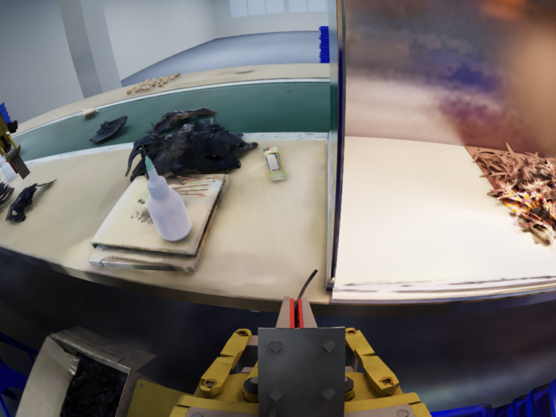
Query: Would the dark jagged sheets at (198, 138) remain out ahead of the end effector after it moves 100 millimetres forward? Answer in JSON.
Result: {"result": true}
Query: What would it take, sideways and vertically, for the arm to point at the dark jagged sheets at (198, 138) in millimeters? Answer in JSON. Use signs: + is right and up.
Result: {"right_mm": -148, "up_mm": 172}
